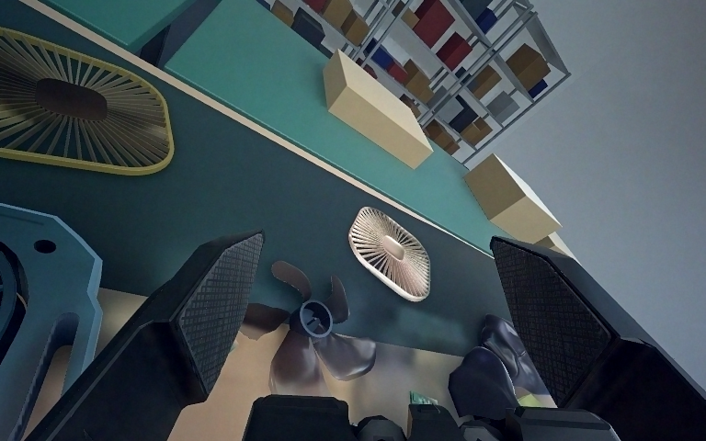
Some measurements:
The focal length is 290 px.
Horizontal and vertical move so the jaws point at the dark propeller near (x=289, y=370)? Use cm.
left 6.4 / down 16.7
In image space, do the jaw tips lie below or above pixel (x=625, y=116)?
below
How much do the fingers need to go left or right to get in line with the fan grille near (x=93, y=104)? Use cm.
left 25.5
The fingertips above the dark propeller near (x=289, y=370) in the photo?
yes
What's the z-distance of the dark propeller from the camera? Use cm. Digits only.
23.5
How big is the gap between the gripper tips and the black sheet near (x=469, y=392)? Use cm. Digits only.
35.2
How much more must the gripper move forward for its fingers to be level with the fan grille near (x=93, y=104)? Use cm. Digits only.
18.6
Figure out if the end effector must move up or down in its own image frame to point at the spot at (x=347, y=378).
down
